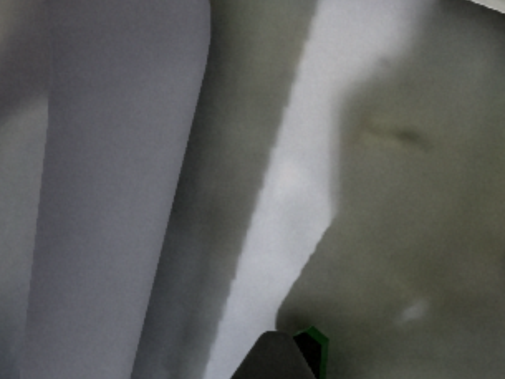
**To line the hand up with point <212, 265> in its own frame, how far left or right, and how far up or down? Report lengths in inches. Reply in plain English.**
To center point <212, 265> on the tool axis, the gripper moves 0.4 in to the left and 0.5 in up.

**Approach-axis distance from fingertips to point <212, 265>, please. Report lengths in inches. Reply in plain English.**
Counting only the direction the gripper points, point <212, 265> is ahead of the jaw tips by 0.3 in.

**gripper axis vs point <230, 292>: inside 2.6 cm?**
Yep

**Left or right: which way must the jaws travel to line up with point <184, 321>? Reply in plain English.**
To reach point <184, 321>, the hand has to go left.

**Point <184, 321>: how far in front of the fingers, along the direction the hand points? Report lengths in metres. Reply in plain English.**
The forward distance from the fingertips along the gripper's axis to point <184, 321> is 0.012 m.

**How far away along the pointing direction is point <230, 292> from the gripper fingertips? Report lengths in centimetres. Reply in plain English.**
In the gripper's forward direction, the gap from the tips to point <230, 292> measures 0.6 cm.

